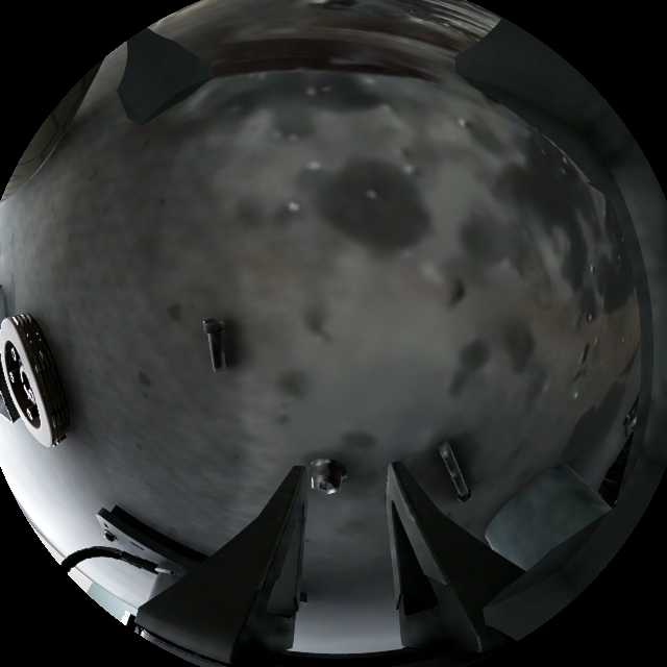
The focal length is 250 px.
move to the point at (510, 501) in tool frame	Right 5 inches, down 3 inches, forward 0 inches
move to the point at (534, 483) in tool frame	Right 6 inches, down 2 inches, forward 0 inches
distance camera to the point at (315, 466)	4 inches
